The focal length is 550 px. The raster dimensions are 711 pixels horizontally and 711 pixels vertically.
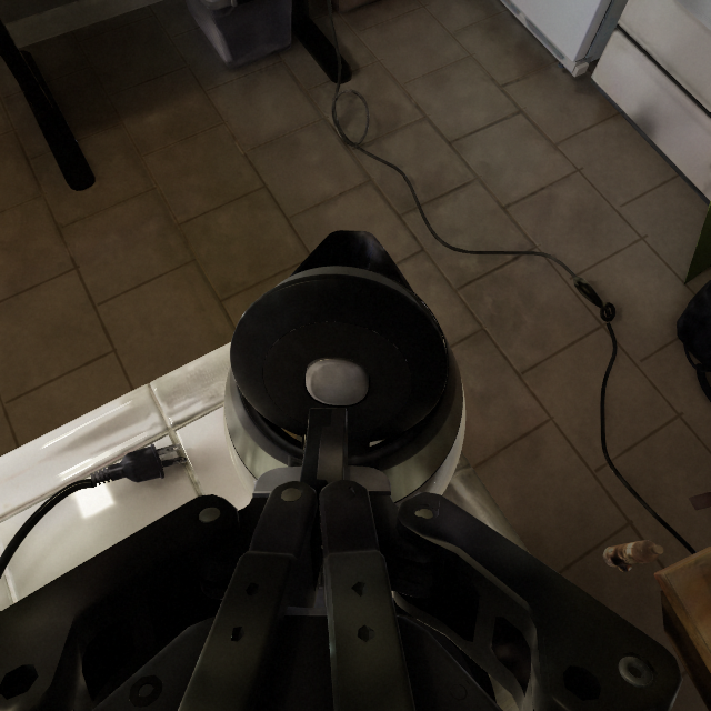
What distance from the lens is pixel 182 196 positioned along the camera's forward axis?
1.72m

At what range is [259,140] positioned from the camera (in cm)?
181.8

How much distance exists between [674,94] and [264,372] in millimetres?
1934

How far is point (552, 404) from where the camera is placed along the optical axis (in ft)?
4.81

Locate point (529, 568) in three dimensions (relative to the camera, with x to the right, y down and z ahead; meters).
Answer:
(0.034, 0.042, 0.108)

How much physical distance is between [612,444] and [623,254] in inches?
23.63

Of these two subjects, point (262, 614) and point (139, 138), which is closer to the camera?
point (262, 614)

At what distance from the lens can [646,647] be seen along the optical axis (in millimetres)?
93

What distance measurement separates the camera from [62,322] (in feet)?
5.05

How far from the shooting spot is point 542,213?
171.7cm

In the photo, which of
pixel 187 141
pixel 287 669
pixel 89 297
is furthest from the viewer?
pixel 187 141

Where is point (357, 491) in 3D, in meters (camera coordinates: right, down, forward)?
(0.000, 0.032, 0.128)

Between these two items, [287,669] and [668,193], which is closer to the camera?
[287,669]

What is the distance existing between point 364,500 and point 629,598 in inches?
55.87

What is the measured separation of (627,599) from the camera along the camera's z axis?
50.35 inches

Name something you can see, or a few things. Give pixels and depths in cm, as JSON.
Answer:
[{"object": "black power cord", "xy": [140, 463], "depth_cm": 43.4}]

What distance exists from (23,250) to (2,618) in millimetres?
1824

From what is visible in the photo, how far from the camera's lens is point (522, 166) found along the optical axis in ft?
5.88
